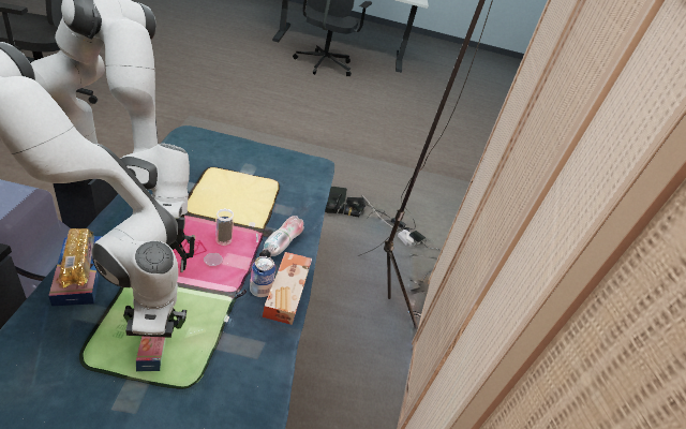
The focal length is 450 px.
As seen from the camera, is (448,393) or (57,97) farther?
(57,97)

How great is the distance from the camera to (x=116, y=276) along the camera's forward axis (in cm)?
87.3

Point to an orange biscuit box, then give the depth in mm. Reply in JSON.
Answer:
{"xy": [284, 292], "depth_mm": 1251}

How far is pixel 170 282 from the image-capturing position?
0.891m

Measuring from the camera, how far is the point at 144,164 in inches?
44.12

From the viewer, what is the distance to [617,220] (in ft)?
1.665

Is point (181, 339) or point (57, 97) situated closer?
point (181, 339)

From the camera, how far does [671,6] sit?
69.4 centimetres

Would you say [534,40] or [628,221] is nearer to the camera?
[628,221]

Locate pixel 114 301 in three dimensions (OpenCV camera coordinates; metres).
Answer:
(-0.599, 0.229, 1.172)

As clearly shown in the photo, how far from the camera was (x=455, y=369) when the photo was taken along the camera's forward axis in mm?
1153

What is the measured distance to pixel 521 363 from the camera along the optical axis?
0.650m

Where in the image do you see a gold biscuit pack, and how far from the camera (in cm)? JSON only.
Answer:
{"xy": [78, 271], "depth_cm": 112.1}

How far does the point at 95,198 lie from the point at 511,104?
61.68 inches

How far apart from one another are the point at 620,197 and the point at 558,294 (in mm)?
150

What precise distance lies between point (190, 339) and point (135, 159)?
0.474 meters

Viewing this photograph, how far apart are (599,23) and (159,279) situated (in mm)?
1115

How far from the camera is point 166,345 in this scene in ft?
3.632

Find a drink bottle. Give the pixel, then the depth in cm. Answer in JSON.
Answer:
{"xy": [272, 243], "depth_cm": 138.1}

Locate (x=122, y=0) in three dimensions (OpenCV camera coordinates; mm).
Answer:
(-551, -535, 1120)
